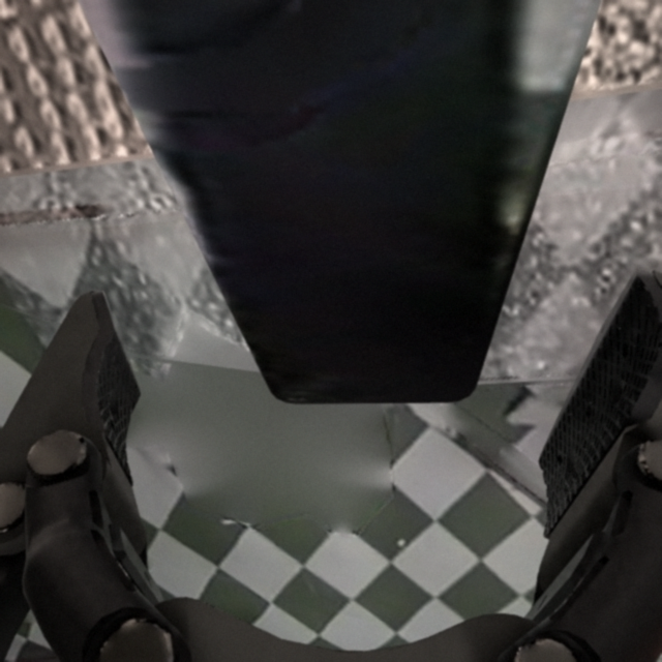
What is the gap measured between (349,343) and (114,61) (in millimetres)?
89

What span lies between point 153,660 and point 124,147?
0.103 m

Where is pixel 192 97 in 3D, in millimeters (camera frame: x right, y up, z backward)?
(-26, 44, -108)

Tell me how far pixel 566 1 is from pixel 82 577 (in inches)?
4.35

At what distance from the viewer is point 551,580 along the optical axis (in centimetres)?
10.1

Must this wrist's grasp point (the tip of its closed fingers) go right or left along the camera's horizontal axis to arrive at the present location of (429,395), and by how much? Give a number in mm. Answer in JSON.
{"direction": "right", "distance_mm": 25}

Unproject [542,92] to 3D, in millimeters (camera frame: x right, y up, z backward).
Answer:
(40, 45, -106)

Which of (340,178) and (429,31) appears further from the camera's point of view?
(340,178)

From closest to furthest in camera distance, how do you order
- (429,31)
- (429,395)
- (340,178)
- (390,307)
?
(429,31), (340,178), (390,307), (429,395)

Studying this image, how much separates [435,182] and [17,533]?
0.099 metres

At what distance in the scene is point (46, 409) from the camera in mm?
96

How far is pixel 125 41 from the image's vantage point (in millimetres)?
101

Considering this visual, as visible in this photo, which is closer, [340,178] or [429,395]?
[340,178]

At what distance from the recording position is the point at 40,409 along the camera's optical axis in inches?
3.80

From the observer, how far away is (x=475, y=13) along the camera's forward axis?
0.096m

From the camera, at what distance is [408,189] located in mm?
122

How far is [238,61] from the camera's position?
4.05 inches

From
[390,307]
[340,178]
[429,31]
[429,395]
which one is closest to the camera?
[429,31]

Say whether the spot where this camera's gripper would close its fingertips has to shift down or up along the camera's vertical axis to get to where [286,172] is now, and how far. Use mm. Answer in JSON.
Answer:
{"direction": "up", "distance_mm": 23}

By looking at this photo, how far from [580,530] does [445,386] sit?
0.286ft

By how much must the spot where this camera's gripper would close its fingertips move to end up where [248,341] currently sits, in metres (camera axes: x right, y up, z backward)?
(-0.029, -0.013, -0.029)

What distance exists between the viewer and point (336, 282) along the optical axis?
0.143 metres

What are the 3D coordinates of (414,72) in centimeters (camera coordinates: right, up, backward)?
(1.5, 4.7, -10.4)

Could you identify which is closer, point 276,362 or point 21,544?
point 21,544

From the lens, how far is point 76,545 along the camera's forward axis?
2.58 inches

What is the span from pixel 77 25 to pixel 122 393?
7.3cm

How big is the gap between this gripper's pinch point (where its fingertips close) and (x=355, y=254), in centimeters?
0.9
